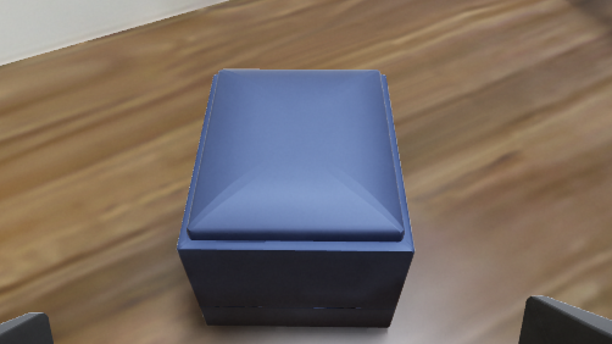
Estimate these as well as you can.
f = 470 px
camera to point (578, 31) distance pls
Answer:
about 25.5cm
For the log: distance between point (578, 31) and point (552, 64)?
Answer:
about 3.7cm
Say how far point (437, 6) is from point (515, 82).
Answer:
about 7.2cm
In this picture, how far from the camera is point (109, 239)?
Answer:
about 17.1cm
Camera distance of the dark blue ring box at (256, 244)?
Answer:
about 11.4cm
